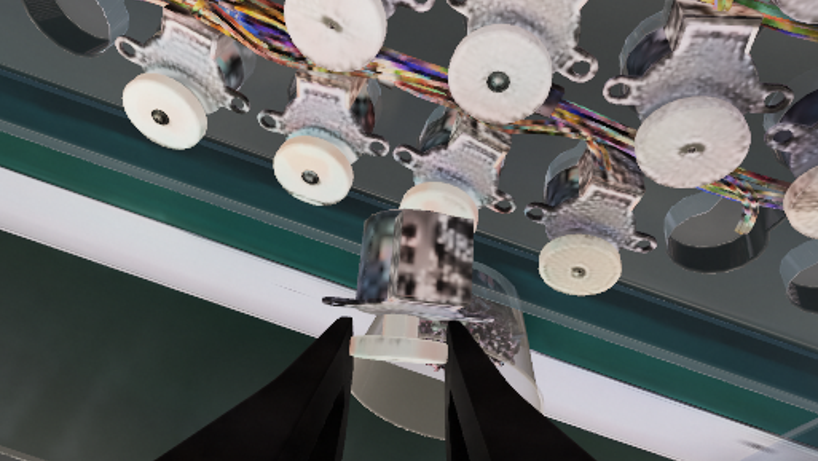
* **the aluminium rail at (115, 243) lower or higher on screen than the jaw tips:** higher
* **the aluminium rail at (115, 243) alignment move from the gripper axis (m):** left by 0.142, down by 0.044
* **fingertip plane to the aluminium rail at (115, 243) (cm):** 11.5
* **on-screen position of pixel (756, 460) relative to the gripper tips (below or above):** below
